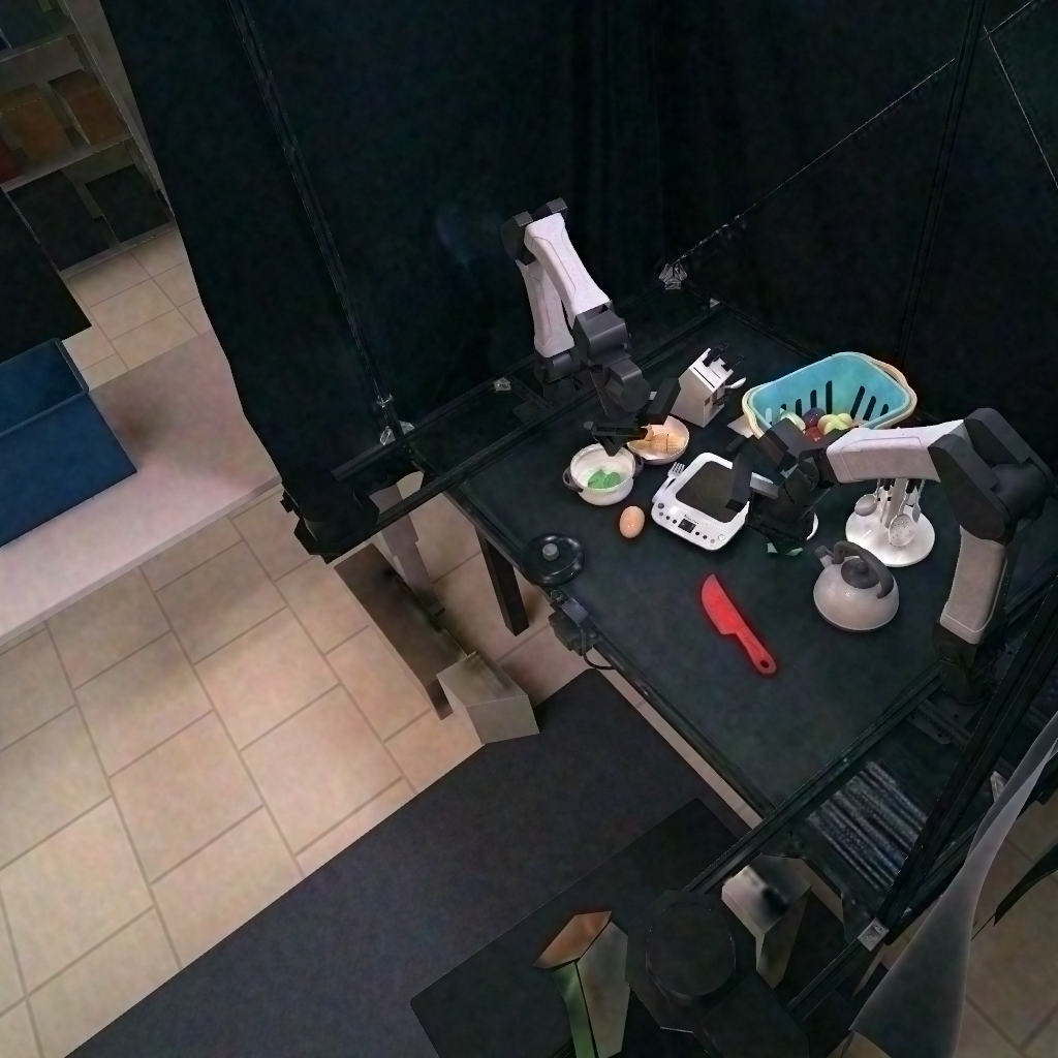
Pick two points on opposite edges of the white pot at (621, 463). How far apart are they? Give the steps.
Physical span ≈ 12.2 cm
Edges: (573, 457), (632, 488)
Span in pixels = sqrt((632 - 573)^2 + (488 - 457)^2) = 67 px
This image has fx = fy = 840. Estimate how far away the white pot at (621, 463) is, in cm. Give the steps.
Distance from the camera = focal length * physical span / span in pixels = 840 * 12.2 / 67 = 153.0 cm
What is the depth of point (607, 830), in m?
1.911
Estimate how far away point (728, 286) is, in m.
1.816
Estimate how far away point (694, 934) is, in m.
0.978
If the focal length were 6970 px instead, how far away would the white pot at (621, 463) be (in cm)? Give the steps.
Distance from the camera = focal length * physical span / span in pixels = 6970 * 12.2 / 67 = 1269.2 cm
